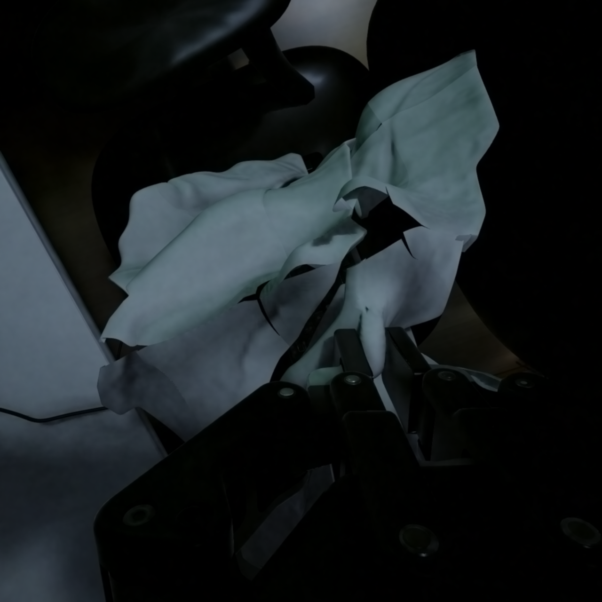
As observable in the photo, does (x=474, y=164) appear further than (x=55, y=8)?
No

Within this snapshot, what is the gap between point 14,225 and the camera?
1.352ft

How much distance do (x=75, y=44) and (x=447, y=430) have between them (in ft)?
1.526

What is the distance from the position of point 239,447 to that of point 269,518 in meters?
0.197

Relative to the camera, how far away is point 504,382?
0.121 meters

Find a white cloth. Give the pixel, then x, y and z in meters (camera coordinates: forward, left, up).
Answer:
(196,261), at (0.290, 0.066, 0.025)

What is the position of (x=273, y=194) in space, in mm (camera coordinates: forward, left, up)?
(310, 19, 72)

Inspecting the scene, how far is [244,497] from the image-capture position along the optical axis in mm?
102

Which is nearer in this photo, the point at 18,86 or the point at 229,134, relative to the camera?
the point at 229,134

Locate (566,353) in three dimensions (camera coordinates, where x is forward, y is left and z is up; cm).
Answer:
(49.5, -28.7, -5.7)

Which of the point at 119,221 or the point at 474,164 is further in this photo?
the point at 119,221

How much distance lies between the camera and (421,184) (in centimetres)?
26.8

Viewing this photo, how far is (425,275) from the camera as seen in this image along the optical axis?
0.206m

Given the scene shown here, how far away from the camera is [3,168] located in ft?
1.312

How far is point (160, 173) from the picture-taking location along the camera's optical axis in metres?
0.658

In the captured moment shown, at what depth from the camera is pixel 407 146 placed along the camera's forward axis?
1.038 feet

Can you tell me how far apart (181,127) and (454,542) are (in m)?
0.669

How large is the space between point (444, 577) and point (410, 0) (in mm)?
532
